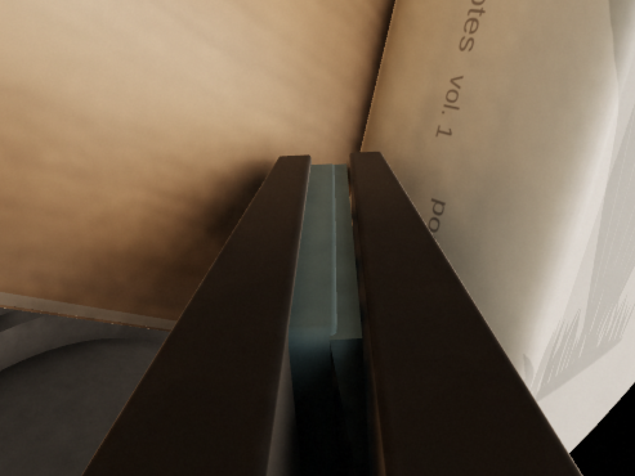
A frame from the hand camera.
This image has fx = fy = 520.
the surface at (298, 151) height off gripper centerline, wrist view = up 1.3 centimetres
lateral gap from the jaws to the surface at (298, 151) = left 0.5 centimetres
